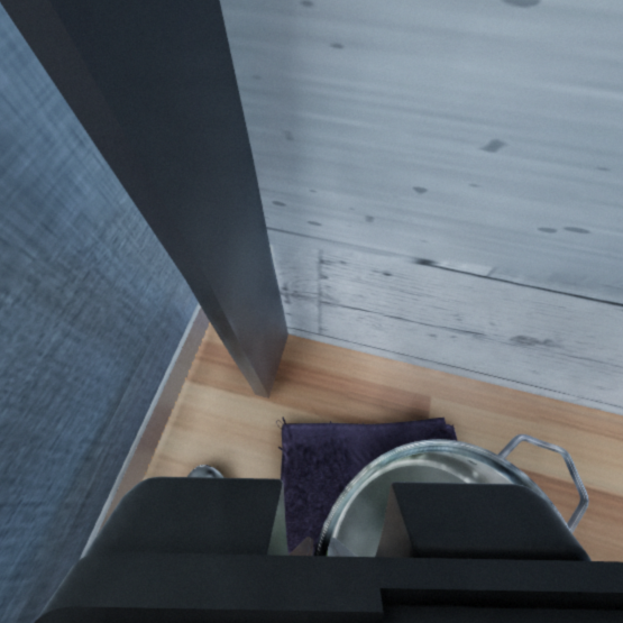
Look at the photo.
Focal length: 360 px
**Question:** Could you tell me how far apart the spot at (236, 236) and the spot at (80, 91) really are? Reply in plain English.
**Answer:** A straight line from the spot at (236, 236) to the spot at (80, 91) would be 6.3 centimeters long.

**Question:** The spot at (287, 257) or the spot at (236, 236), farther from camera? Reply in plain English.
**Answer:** Of the spot at (287, 257) and the spot at (236, 236), the one with the larger depth is the spot at (287, 257).

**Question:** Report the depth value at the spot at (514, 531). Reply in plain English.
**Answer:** From the viewpoint of this photo, the spot at (514, 531) is 4.1 centimeters away.

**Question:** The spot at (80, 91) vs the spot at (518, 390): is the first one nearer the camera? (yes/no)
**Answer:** yes

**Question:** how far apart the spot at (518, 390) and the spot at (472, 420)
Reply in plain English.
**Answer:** Straight-line distance, the spot at (518, 390) to the spot at (472, 420): 3.9 centimeters.

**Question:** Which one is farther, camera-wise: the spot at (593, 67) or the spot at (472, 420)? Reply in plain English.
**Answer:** Checking the spot at (593, 67) against the spot at (472, 420), the farther from the camera turns out to be the spot at (472, 420).

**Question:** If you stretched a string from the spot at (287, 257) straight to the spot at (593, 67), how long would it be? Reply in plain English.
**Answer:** The direct distance between the spot at (287, 257) and the spot at (593, 67) works out to 11.8 centimeters.

